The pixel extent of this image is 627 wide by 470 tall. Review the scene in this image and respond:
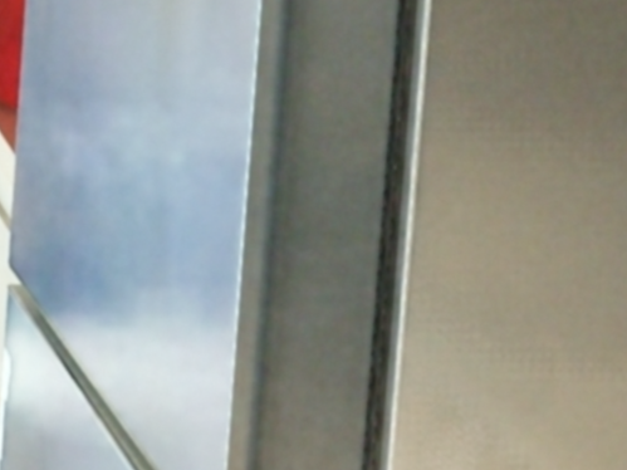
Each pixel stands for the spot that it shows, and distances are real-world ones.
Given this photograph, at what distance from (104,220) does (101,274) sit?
0.95 inches

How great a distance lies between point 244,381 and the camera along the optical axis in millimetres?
2416

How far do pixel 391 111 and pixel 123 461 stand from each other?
286mm

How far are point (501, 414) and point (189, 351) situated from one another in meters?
0.144

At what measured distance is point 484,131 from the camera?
7.925ft

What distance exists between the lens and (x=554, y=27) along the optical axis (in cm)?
241.3

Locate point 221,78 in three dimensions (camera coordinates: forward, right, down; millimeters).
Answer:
(2460, -36, -62)

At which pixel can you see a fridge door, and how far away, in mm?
(259, 230), 2406 mm

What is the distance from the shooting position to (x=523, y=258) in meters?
2.428

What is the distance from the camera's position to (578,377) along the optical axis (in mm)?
2441

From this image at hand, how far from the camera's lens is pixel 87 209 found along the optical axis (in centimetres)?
277.7

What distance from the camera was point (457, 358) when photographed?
2431 millimetres

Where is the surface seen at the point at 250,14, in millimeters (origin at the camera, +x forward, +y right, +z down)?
(2405, -24, -85)

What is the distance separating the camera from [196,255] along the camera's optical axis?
8.201ft
